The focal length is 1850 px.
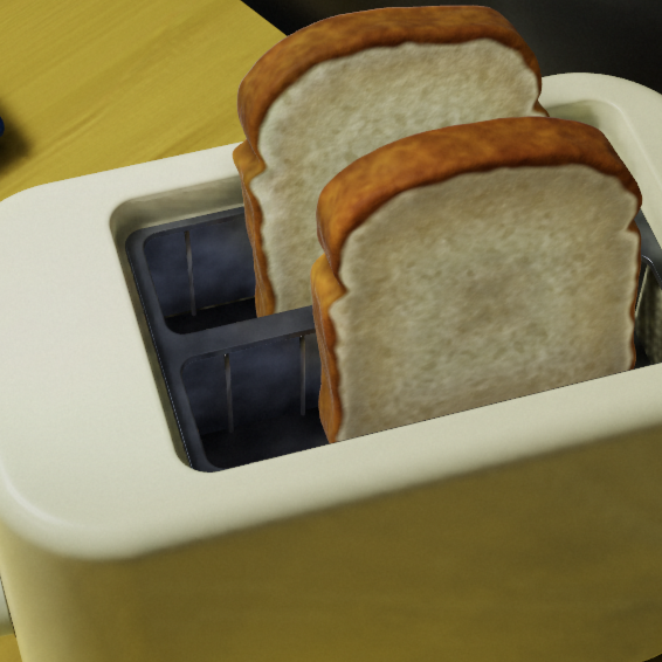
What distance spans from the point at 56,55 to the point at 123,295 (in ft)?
0.98

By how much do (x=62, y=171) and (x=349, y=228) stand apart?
0.30 meters

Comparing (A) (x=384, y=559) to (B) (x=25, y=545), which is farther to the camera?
(A) (x=384, y=559)

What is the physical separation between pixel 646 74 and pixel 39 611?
0.838 feet

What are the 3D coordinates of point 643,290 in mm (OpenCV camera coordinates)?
(91, -12, 539)

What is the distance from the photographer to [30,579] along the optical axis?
0.47m

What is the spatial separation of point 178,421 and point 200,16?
0.34 meters

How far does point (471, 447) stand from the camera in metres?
0.47

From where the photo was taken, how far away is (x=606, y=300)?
49.7 centimetres

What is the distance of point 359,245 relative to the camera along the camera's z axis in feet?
1.51

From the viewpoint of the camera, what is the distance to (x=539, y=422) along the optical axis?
1.543 feet

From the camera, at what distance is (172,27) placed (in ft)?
2.55

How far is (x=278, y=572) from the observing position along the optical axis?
0.48 m

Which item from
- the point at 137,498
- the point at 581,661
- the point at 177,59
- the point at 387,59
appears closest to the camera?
the point at 137,498

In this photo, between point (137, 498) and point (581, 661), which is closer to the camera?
point (137, 498)

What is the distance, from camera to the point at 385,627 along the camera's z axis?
521 mm

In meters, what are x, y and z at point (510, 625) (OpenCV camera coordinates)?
(0.053, 0.086, 0.544)

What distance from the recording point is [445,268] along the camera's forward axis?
0.47 m

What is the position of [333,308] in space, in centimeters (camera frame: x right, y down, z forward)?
(0.1, -0.6, 47.1)

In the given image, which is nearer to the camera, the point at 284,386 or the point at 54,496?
the point at 54,496

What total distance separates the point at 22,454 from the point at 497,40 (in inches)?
6.52

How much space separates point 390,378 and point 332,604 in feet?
0.21

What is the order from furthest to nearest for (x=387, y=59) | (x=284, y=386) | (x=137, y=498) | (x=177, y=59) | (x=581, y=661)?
(x=177, y=59), (x=581, y=661), (x=284, y=386), (x=387, y=59), (x=137, y=498)
